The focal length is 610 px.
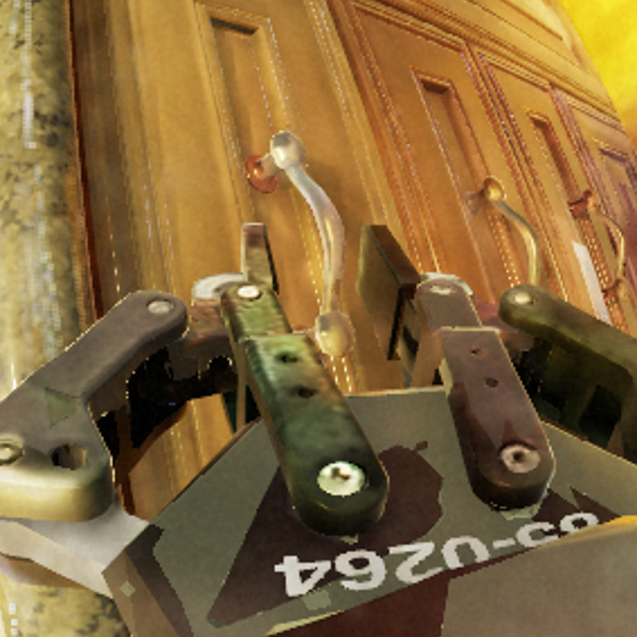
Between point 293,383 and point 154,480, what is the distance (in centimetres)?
10.6

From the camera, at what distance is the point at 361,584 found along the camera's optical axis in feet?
0.226

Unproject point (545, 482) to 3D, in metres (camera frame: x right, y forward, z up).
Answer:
(0.031, 0.079, -0.024)

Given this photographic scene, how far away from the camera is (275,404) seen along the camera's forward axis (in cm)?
8.9

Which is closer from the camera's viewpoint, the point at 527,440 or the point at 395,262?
the point at 527,440

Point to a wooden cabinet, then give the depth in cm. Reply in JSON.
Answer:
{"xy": [516, 91], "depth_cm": 47.7}

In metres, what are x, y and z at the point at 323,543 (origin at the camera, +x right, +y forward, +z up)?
(0.001, 0.074, -0.029)

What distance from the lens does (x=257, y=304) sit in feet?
0.397

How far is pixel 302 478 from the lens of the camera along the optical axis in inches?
3.02

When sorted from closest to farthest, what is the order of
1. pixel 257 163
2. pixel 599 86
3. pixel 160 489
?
pixel 160 489
pixel 257 163
pixel 599 86

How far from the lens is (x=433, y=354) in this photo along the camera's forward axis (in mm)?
114

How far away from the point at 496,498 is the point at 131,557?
4.8 cm

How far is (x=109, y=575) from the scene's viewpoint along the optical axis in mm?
71

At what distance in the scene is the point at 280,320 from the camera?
0.116 meters

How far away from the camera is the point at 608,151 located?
2.045 ft

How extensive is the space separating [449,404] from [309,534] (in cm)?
3.6

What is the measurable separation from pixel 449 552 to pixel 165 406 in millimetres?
72

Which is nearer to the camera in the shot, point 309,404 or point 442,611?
point 442,611
